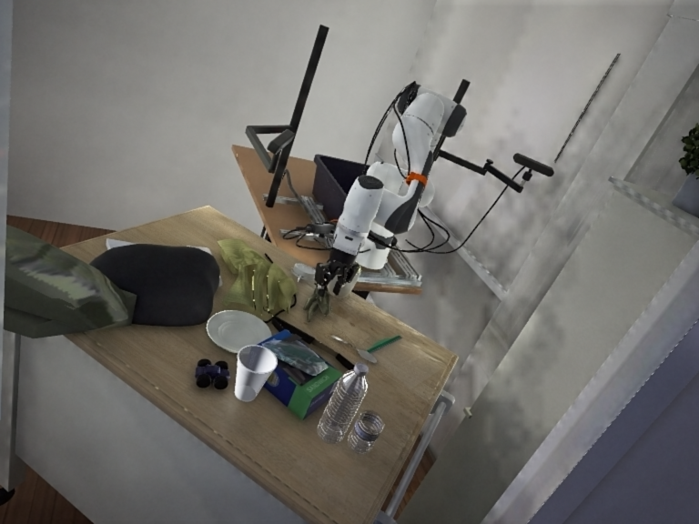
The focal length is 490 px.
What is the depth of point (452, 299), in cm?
246.4
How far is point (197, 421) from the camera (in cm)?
100.6
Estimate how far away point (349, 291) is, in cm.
157.4
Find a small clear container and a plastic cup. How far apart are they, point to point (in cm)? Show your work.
Small clear container: at (362, 437), depth ≈ 104.4 cm
Plastic cup: at (260, 361), depth ≈ 110.8 cm
Offset in the image plane ≈ 27.4 cm
Depth offset = 110.8 - 104.4 = 6.4 cm
Total distance = √(offset in the image plane² + depth offset²) = √(27.4² + 6.4²) = 28.1 cm
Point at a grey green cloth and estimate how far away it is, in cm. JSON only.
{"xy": [35, 298], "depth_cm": 97.8}
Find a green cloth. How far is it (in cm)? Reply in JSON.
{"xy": [276, 279], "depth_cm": 147.4}
